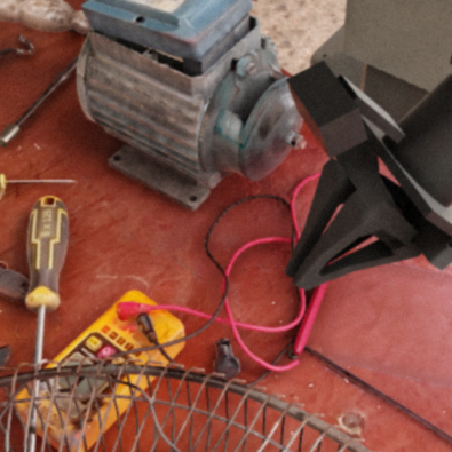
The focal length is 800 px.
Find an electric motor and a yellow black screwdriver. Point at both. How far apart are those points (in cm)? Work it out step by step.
Electric motor: at (159, 101), depth ≈ 54.4 cm
Yellow black screwdriver: at (39, 245), depth ≈ 54.9 cm
Difference across the image ≈ 12.9 cm
Depth difference = 54.9 − 54.4 = 0.5 cm
Total distance = √(difference across the image² + depth difference²) = √(12.9² + 0.5²) = 12.9 cm
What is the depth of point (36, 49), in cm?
72.7
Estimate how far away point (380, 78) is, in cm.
97.3
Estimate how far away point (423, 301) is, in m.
0.558
